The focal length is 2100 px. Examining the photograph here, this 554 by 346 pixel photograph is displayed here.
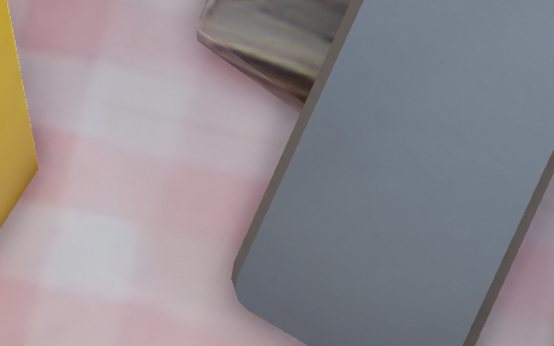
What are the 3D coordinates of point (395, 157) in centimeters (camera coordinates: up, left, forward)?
(0.4, -3.4, 60.8)

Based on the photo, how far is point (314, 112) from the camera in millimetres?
613

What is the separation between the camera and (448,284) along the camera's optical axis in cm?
60.3

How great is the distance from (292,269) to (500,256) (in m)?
0.061

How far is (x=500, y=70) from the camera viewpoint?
60.2 centimetres

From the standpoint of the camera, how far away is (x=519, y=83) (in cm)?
60.1

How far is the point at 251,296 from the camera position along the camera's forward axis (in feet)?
2.018

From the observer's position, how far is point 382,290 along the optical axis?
607 millimetres

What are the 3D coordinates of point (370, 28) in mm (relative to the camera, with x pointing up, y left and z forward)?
(42, -27, 610)

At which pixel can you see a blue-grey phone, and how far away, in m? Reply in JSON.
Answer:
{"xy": [359, 231], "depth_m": 0.609}

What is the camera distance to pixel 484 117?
0.603 metres

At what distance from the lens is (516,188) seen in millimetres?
600

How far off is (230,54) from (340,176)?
0.232 feet

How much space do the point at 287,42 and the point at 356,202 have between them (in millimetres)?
73

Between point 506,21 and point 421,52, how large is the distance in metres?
0.026
